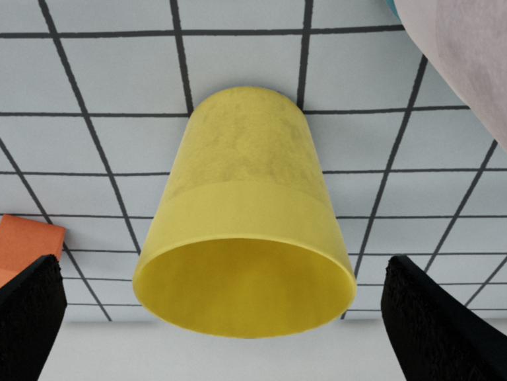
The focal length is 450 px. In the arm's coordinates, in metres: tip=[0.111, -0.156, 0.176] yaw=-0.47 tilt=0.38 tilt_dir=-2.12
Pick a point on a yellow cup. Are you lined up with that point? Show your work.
Yellow cup: pixel (202, 257)
Where the gripper would land: (233, 113)
Gap right in the image ≈ -0.013 m
Gap up in the image ≈ -0.041 m
Image right, in the arm's axes = (cos(yaw), sin(yaw)) = (cos(-0.47), sin(-0.47)) = (0.892, -0.453)
Image up, in the arm's axes = (-sin(yaw), cos(yaw)) = (0.453, 0.892)
Move = gap right × image right + gap up × image up = -0.013 × (0.892, -0.453) + (-0.041) × (0.453, 0.892) = (-0.030, -0.031) m
Target = tip + move = (0.111, -0.156) + (-0.030, -0.031) = (0.081, -0.187) m
Distance to move = √((-0.030)² + (-0.031)²) = 0.043 m
Lined up (within 0.02 m)? 0.043 ≥ 0.02, so no
